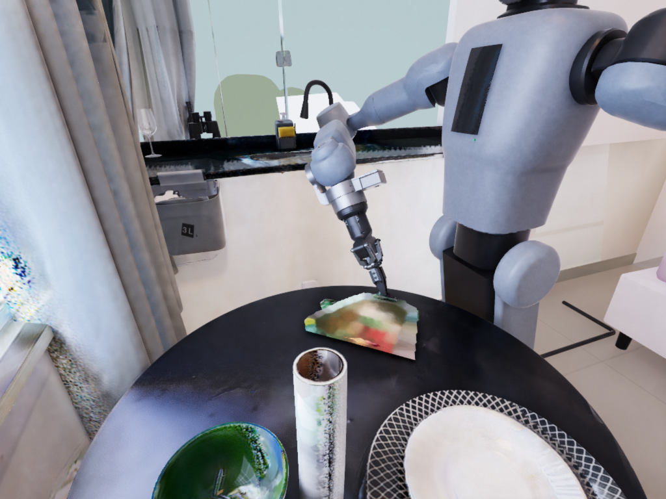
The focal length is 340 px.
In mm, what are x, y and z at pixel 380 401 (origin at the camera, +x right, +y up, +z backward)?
(71, -230, -515)

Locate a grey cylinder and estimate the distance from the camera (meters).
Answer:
(320, 398), 0.290 meters

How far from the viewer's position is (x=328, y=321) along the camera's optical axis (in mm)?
677

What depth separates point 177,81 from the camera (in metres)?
1.70

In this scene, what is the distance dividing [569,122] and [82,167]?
752 millimetres

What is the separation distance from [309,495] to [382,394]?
7.99 inches

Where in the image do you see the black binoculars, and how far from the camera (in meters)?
(193,129), 1.754 meters

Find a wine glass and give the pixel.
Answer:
(147, 121)

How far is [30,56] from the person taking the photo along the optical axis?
1.285 feet

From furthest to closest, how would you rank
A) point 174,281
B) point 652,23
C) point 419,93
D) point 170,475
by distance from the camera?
point 174,281
point 419,93
point 652,23
point 170,475

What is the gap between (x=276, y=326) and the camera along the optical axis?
0.68 m

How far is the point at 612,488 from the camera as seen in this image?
37.0 cm

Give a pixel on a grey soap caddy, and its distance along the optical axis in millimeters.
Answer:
(286, 142), 1758 millimeters

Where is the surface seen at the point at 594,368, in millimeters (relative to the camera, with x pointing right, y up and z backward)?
(1219, -554, -1589)

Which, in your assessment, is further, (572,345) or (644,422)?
(572,345)

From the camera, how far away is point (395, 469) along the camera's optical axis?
39.6 centimetres

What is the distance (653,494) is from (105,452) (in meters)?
1.57

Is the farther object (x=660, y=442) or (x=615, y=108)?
(x=660, y=442)

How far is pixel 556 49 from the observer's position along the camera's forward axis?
50.5 cm

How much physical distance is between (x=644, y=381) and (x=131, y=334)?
201.4 centimetres

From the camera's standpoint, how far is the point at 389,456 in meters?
0.41
